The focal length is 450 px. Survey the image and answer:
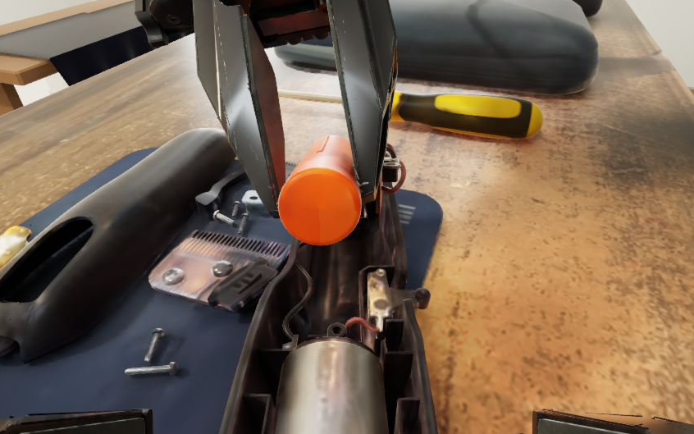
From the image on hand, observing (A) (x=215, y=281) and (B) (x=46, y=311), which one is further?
(A) (x=215, y=281)

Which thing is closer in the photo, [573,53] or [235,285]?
[235,285]

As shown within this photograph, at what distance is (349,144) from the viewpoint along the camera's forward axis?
0.498 feet

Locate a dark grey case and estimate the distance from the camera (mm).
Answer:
(447,28), 332 mm

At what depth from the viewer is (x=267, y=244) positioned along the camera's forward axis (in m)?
0.192

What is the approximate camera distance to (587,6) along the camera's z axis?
50.7 cm

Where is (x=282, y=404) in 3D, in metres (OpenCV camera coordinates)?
(-0.015, 0.044, 0.106)

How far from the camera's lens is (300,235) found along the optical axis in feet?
0.338

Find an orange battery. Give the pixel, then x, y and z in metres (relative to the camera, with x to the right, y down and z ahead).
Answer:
(304,211), at (-0.009, -0.001, 0.101)

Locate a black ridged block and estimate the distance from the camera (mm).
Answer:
[234,289], 160 mm

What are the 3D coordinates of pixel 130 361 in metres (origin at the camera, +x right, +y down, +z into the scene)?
(-0.071, 0.047, 0.150)

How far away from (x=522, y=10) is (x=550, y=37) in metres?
0.046

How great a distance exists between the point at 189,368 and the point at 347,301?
5.7cm

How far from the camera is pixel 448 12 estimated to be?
0.344m

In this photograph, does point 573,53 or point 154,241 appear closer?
point 154,241

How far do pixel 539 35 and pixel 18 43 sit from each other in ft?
5.377

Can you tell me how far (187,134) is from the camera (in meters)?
0.243

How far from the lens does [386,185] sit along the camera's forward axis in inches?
6.89

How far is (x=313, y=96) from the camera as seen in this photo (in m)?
0.296

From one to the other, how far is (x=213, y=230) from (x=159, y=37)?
3.31 inches
